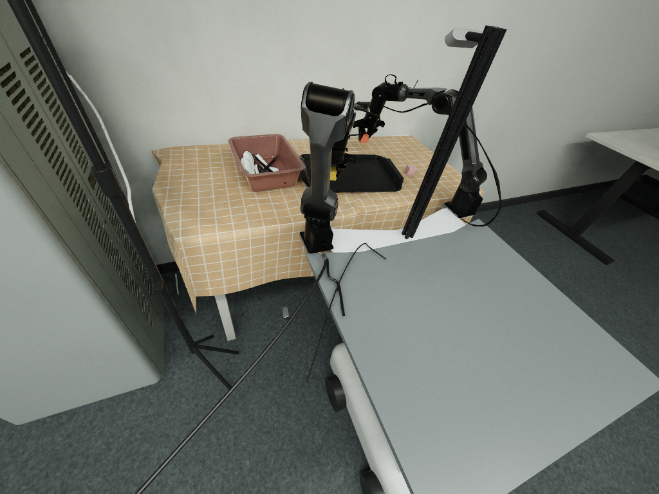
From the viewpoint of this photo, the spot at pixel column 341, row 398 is 114.6 centimeters away.
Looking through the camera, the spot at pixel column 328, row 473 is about 107.0 centimeters away.
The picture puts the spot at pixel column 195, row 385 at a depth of 122.9 centimeters.
